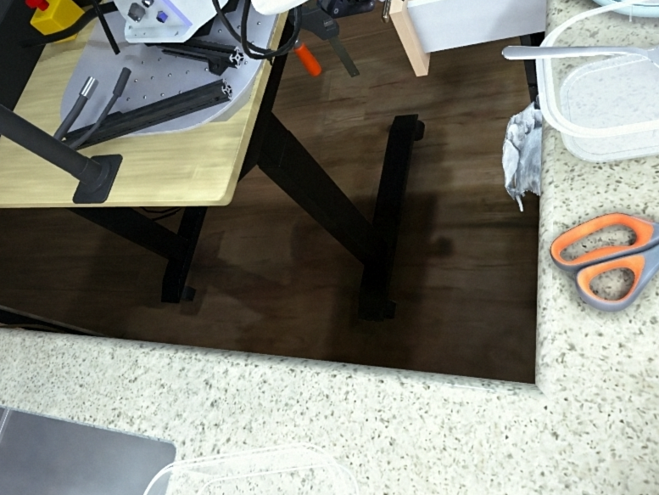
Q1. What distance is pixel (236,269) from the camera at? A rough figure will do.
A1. 1.7 m

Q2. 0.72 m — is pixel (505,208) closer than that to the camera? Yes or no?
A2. no

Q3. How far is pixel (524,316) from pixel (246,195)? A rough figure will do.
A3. 1.1 m

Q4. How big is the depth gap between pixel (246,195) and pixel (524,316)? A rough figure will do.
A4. 0.6 m

